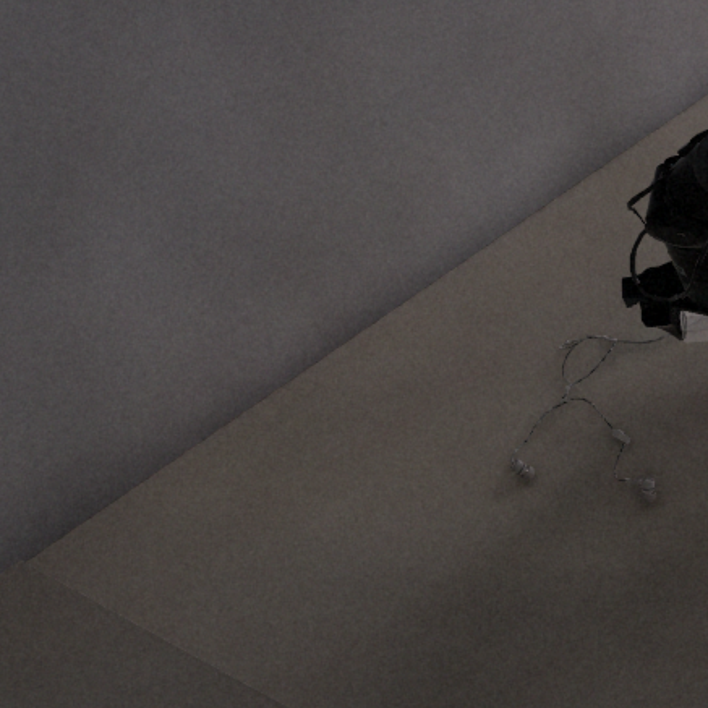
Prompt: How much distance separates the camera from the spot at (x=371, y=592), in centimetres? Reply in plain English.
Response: About 311 centimeters.

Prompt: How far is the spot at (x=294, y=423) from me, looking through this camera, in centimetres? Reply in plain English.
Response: Roughly 334 centimeters.

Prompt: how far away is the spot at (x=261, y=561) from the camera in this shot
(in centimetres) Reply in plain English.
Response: I'd estimate 318 centimeters.

